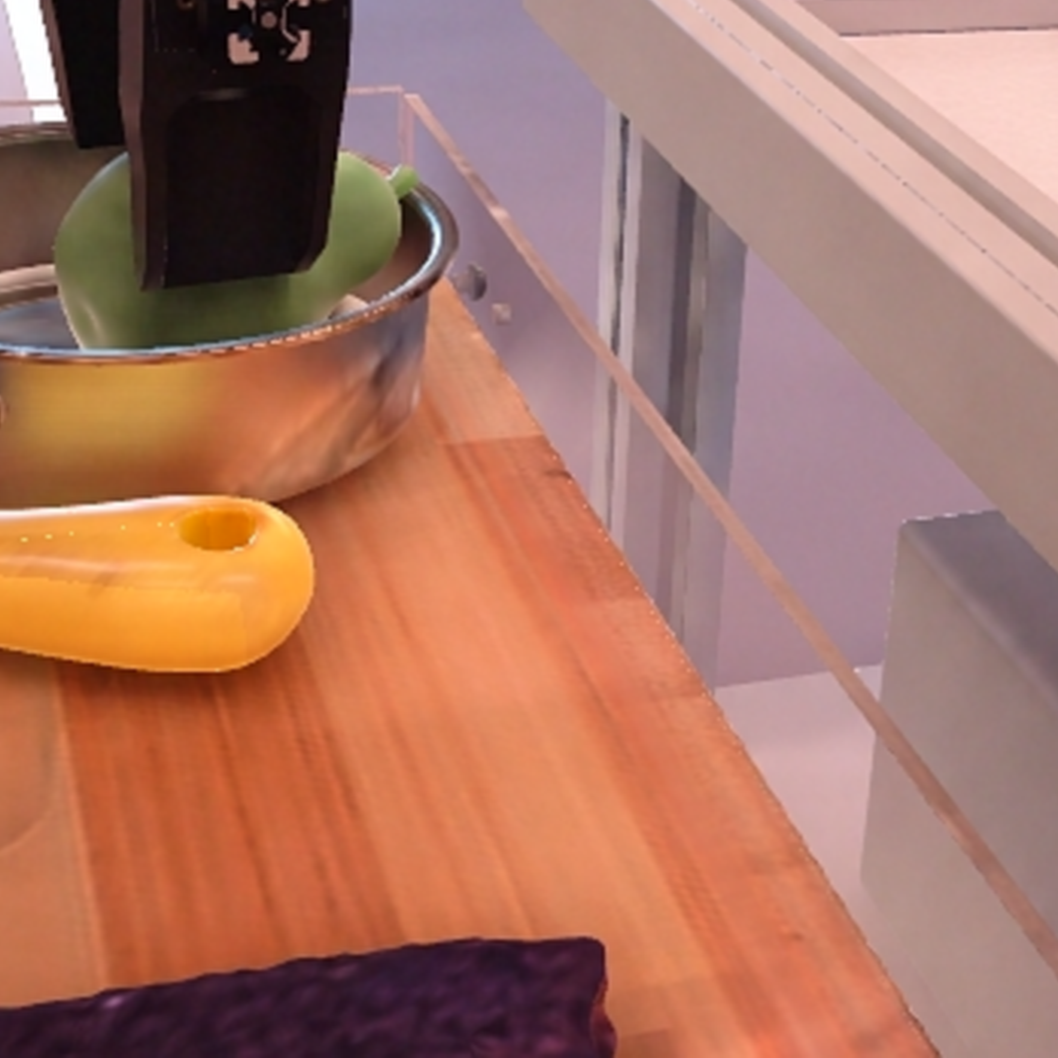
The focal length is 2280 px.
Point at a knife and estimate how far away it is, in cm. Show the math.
Location: (208, 594)
Endpoints: (60, 656), (66, 508)
Span in the image = √((66 − 60)² + (656 − 508)²) = 148 px
Actual span ≈ 1.9 cm
Distance from the camera = focal length × actual span ÷ span in the image = 2280 × 1.9 ÷ 148 = 29.3 cm
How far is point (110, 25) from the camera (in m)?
0.343
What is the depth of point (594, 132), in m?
2.058
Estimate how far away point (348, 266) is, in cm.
34.2
